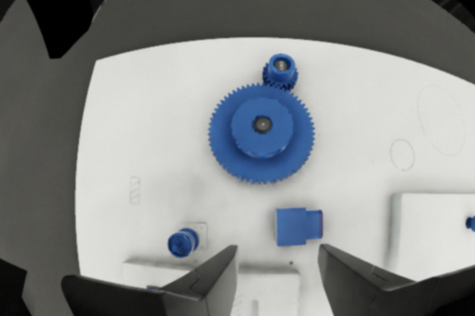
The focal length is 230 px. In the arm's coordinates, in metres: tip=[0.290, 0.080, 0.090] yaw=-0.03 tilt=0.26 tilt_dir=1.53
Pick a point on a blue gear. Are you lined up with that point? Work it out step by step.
Blue gear: at (278, 76)
Where the gripper would land: (274, 243)
Error right in the picture ≈ 0.001 m
Error up in the picture ≈ 0.099 m
Picture right, in the arm's axes = (cos(yaw), sin(yaw)) = (cos(-0.03), sin(-0.03)) = (1.000, -0.030)
Picture up, in the arm's axes = (-sin(yaw), cos(yaw)) = (0.030, 1.000)
Move = error right × picture right + error up × picture up = 0.001 × (1.000, -0.030) + 0.099 × (0.030, 1.000) = (0.004, 0.099) m
Target = tip + move = (0.290, 0.080) + (0.004, 0.099) = (0.294, 0.179) m
Distance to move = √(0.004² + 0.099²) = 0.099 m
Lined up (within 0.02 m)? 0.099 ≥ 0.02, so no
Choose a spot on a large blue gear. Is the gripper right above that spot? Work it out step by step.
Large blue gear: at (257, 155)
Where the gripper would land: (274, 243)
Error right in the picture ≈ -0.011 m
Error up in the picture ≈ 0.051 m
Picture right, in the arm's axes = (cos(yaw), sin(yaw)) = (cos(-0.03), sin(-0.03)) = (1.000, -0.030)
Picture up, in the arm's axes = (-sin(yaw), cos(yaw)) = (0.030, 1.000)
Move = error right × picture right + error up × picture up = -0.011 × (1.000, -0.030) + 0.051 × (0.030, 1.000) = (-0.009, 0.051) m
Target = tip + move = (0.290, 0.080) + (-0.009, 0.051) = (0.281, 0.131) m
Distance to move = √((-0.009)² + 0.051²) = 0.052 m
Lined up (within 0.02 m)? 0.052 ≥ 0.02, so no
